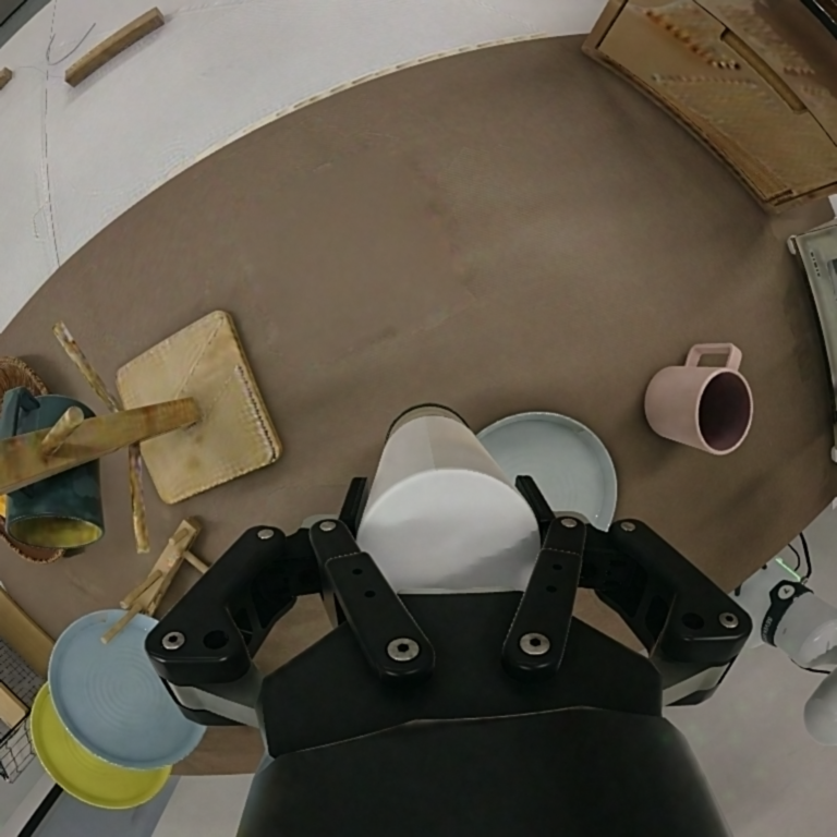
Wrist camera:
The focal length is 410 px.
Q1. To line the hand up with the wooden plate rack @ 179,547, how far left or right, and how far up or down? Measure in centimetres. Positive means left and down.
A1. [26.9, 16.1]

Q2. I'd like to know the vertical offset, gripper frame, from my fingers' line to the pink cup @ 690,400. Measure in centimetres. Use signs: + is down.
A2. -0.7

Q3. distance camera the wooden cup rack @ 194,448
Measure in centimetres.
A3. 37.8

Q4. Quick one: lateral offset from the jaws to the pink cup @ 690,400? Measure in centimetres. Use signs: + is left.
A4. -23.2

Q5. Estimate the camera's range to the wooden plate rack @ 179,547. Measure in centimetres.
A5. 37.5

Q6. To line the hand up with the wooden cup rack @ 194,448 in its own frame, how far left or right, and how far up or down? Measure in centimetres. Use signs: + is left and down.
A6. [24.1, 5.7]

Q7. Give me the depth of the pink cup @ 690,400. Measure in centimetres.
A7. 30.7

